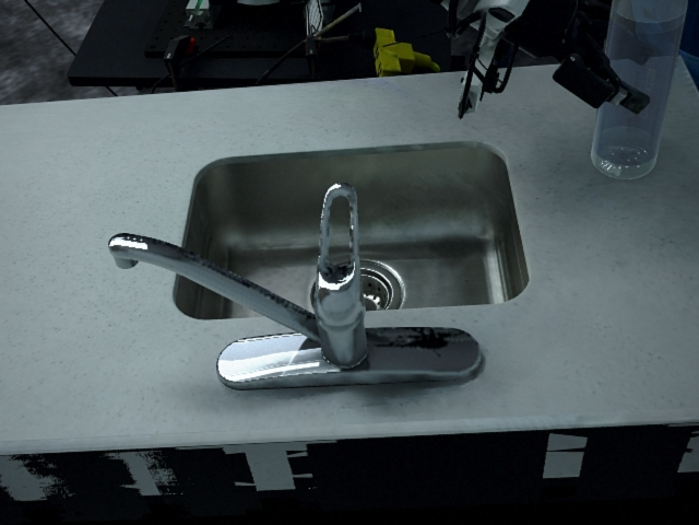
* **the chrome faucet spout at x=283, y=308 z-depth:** 78.1 cm
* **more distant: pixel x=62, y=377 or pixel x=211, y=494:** Pixel x=62, y=377
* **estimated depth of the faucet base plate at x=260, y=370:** 80.9 cm
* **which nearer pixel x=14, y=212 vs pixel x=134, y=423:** Pixel x=134, y=423
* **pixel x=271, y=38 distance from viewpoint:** 139.2 cm
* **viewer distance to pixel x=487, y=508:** 108.9 cm
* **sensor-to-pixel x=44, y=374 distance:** 84.6 cm
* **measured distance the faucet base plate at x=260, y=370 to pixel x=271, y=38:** 74.9 cm
